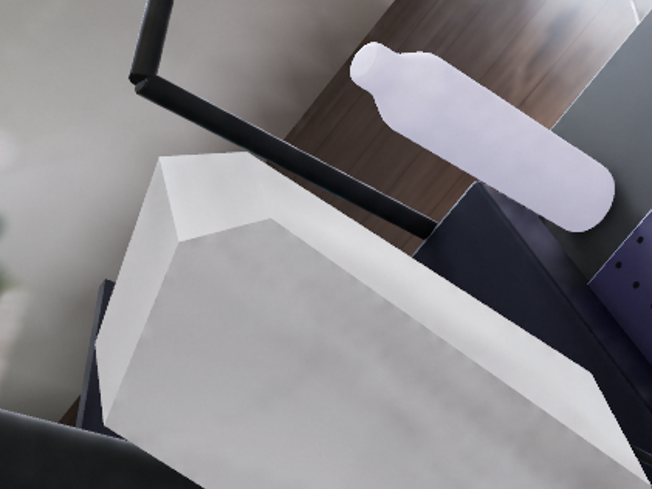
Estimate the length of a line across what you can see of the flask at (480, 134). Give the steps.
True size: about 5.8 cm
Endpoints: (461, 168), (501, 99)
Size in pixels = sqrt((501 - 461)^2 + (168 - 99)^2) = 80 px
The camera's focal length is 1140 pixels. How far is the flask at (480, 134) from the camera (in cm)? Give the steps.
Depth = focal length * true size / size in pixels = 1140 * 5.8 / 80 = 82.7 cm
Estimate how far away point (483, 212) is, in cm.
88.3
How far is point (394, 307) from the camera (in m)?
0.16
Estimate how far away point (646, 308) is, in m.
0.82
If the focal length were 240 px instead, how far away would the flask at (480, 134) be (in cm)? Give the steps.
Depth = focal length * true size / size in pixels = 240 * 5.8 / 80 = 17.4 cm
